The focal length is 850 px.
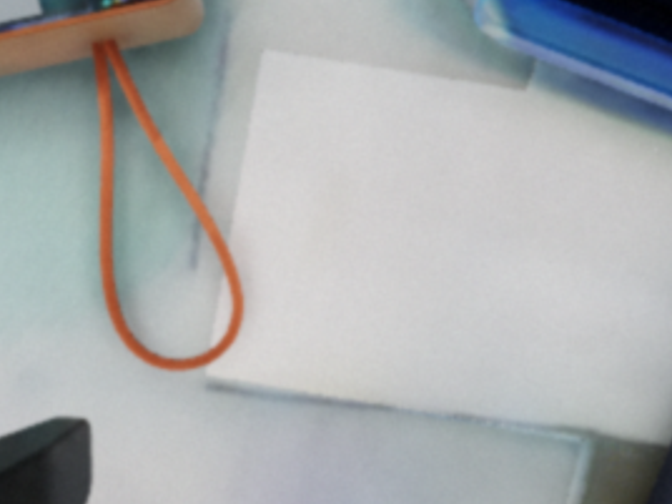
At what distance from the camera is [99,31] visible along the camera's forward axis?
0.255 m

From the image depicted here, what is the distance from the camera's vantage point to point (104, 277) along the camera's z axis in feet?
0.931

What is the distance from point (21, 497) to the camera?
0.300 feet

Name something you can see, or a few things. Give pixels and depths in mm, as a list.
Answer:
- blue tray [565, 26]: 228 mm

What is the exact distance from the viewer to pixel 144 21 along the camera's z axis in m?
0.255

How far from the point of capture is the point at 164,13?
0.251 meters

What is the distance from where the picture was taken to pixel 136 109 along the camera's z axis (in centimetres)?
27.3
